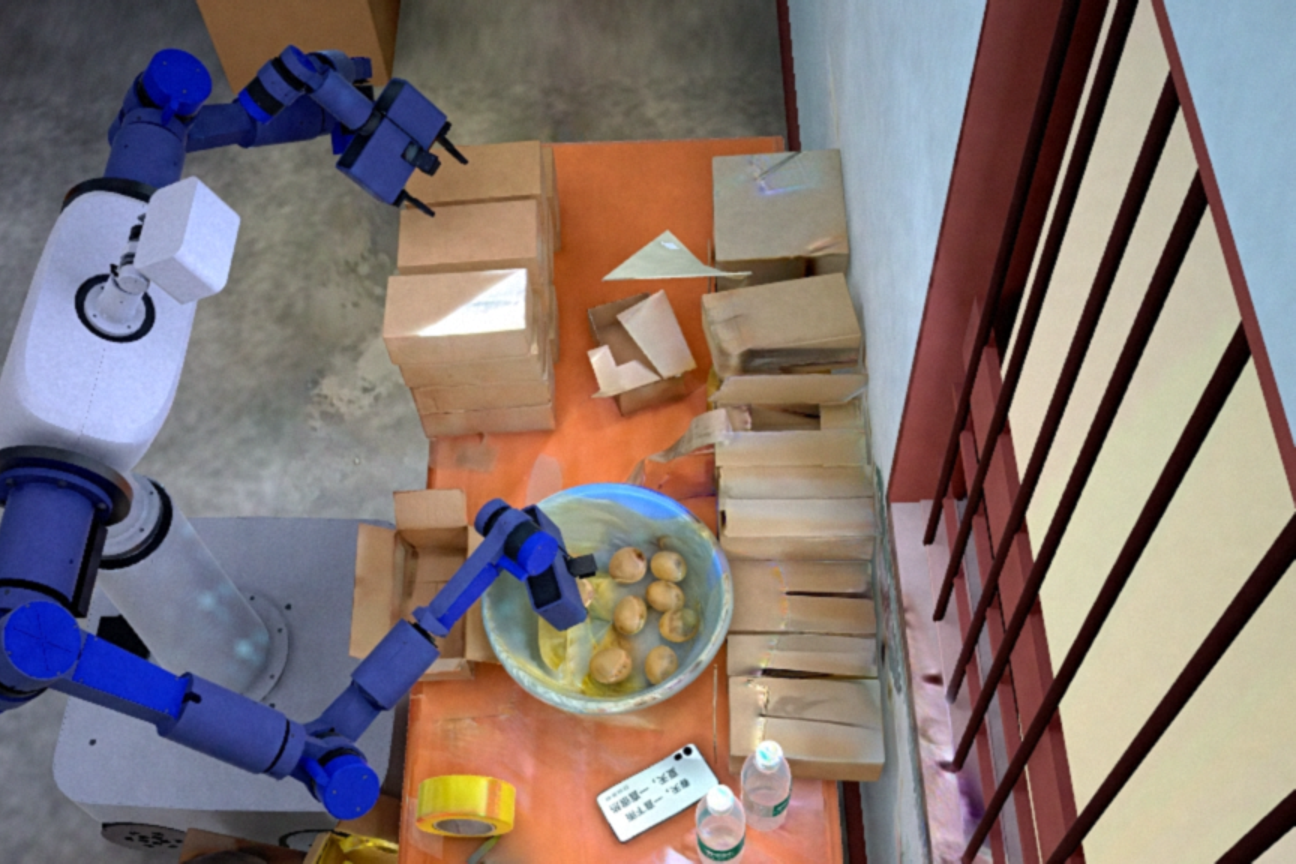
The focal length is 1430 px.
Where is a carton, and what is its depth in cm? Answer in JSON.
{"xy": [771, 333], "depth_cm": 201.6}
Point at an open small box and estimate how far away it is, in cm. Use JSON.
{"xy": [642, 326], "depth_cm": 222.8}
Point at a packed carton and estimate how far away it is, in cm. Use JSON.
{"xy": [411, 323], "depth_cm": 201.5}
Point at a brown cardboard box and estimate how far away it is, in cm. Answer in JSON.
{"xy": [776, 242], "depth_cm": 216.7}
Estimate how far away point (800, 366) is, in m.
2.051
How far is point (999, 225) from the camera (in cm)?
139.5
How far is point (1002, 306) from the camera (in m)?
1.506
